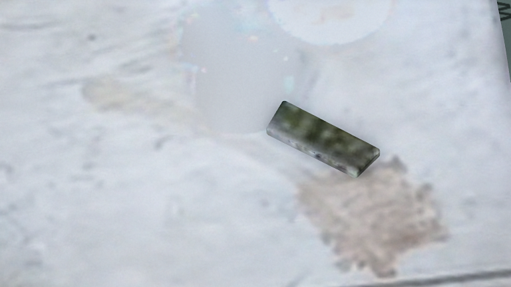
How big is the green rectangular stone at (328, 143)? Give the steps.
Real size ≈ 3.2 cm
Opposite edges: (273, 116), (370, 164)
Apparent size = √((370 - 273)² + (164 - 116)²) = 108 px
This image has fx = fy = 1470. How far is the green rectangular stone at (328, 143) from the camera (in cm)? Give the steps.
Distance = focal length · real size / apparent size = 1470 · 3.2 / 108 = 43.6 cm
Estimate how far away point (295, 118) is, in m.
0.434
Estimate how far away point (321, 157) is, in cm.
42.8
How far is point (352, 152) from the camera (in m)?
0.428
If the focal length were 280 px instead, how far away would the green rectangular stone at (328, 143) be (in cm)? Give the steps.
Distance = focal length · real size / apparent size = 280 · 3.2 / 108 = 8.3 cm
